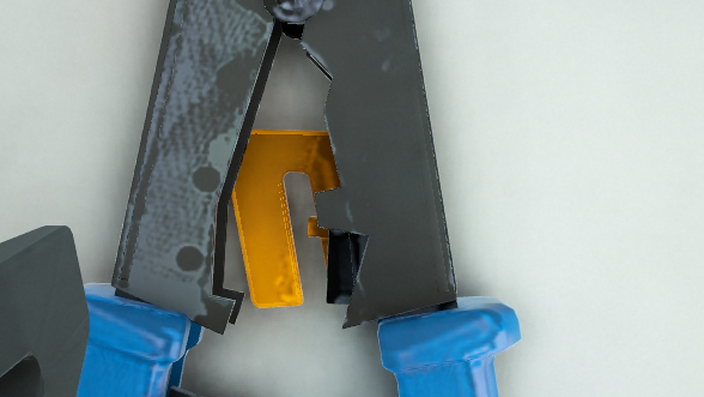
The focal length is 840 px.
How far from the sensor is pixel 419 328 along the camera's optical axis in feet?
0.493

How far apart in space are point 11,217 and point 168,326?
0.159ft

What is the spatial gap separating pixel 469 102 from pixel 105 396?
3.56 inches

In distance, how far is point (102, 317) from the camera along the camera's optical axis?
0.152m

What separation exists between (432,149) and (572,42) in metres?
0.041

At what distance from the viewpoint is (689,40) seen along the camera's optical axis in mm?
170

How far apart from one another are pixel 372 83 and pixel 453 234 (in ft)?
0.124

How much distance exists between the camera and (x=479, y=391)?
152 millimetres

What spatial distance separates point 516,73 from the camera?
0.563 ft

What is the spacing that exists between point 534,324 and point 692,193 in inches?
1.63

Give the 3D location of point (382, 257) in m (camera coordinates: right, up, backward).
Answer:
(0.006, -0.011, -0.154)

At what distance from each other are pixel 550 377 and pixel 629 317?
0.066 ft

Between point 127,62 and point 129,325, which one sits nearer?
point 129,325

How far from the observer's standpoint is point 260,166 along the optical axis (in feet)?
0.555

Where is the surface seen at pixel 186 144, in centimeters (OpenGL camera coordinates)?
(-3.1, 1.0, -15.5)

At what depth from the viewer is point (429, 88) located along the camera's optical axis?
0.565 ft

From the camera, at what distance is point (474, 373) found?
0.498 ft

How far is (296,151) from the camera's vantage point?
16.9cm

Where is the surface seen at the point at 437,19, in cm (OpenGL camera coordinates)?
(1.7, 3.6, -17.2)

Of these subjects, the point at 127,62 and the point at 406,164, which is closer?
the point at 406,164

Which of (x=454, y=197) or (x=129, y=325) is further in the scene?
(x=454, y=197)
